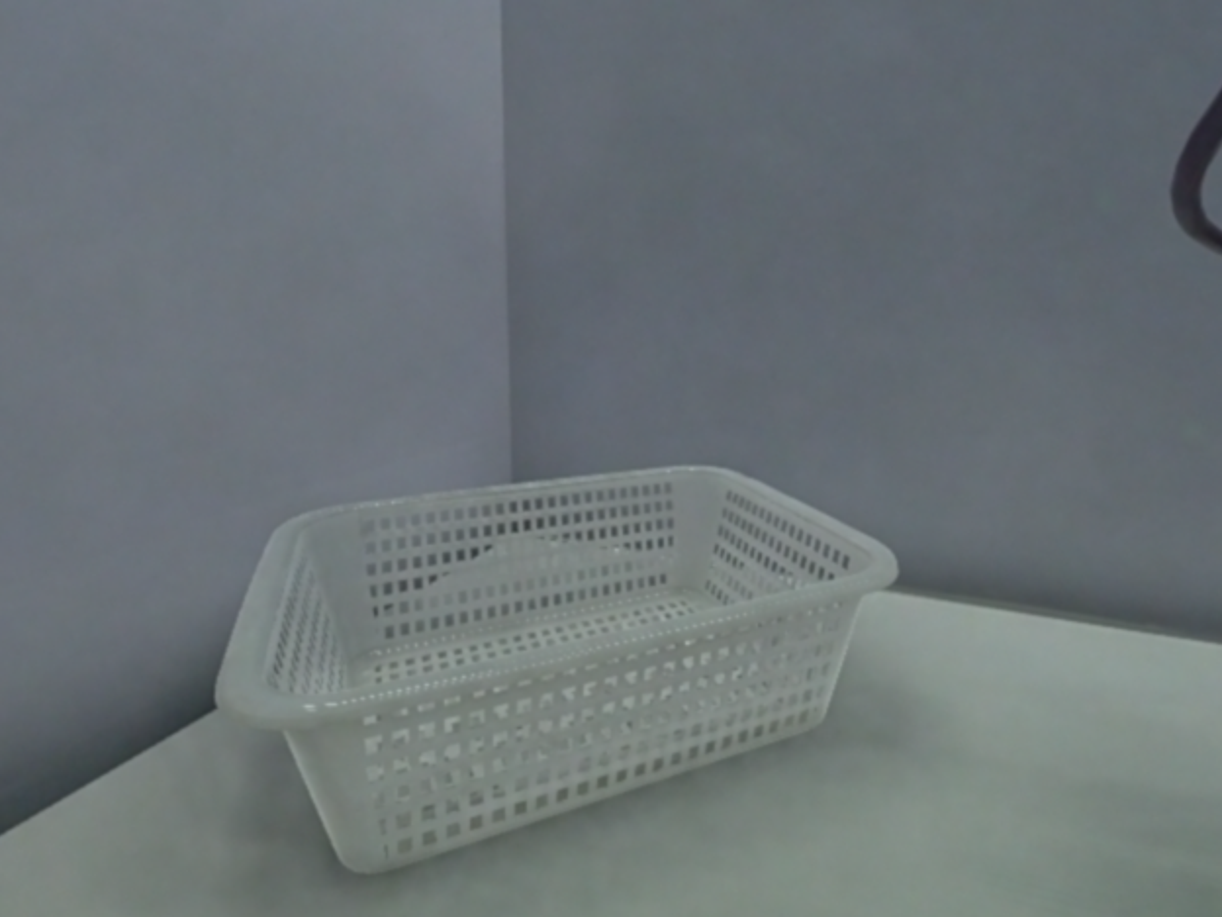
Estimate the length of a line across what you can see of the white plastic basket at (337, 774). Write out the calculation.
Actual size ≈ 34.1 cm
Edge pixels: (248, 724), (846, 525)
Apparent size = √((846 - 248)² + (724 - 525)²) = 630 px
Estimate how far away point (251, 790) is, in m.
0.358
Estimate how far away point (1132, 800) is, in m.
0.356
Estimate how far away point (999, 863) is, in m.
0.317
